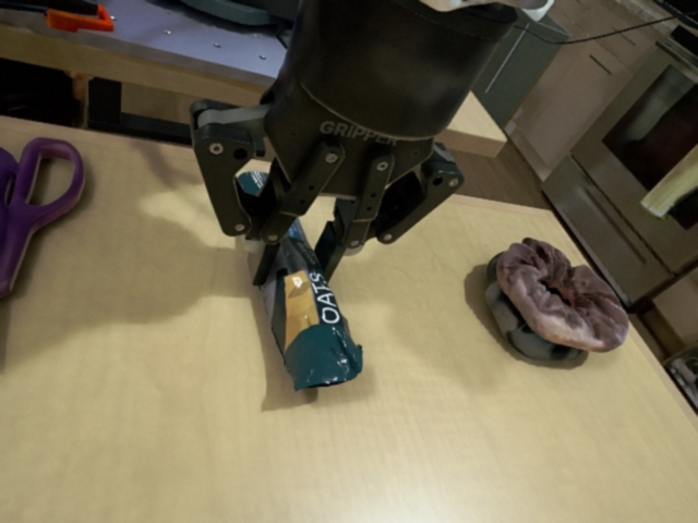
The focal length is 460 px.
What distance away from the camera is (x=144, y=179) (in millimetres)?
298

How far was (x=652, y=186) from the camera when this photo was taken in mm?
1806

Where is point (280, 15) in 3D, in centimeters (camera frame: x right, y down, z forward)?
(-6.5, -23.6, 43.8)

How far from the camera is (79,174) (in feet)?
0.87

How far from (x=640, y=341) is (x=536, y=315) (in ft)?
0.50

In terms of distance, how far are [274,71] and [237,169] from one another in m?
0.26

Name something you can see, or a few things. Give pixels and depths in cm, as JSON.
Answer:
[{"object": "snack bar wrapper", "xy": [292, 307], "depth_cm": 24.3}, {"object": "mauve scrunchie", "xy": [602, 329], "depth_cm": 31.7}, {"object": "purple scissors", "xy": [12, 251], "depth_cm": 22.0}]

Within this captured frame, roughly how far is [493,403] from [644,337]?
6.265ft

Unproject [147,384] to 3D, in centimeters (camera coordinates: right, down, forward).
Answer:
(-9.4, 5.7, 21.2)

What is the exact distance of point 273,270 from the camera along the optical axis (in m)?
0.26

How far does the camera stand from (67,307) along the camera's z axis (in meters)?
0.22

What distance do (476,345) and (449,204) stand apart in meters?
0.16

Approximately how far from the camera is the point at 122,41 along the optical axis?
350mm

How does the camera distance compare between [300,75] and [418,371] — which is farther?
[418,371]

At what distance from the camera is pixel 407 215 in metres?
0.25

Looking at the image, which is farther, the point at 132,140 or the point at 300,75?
the point at 132,140

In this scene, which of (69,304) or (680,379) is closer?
(69,304)

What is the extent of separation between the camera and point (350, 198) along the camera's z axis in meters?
0.23
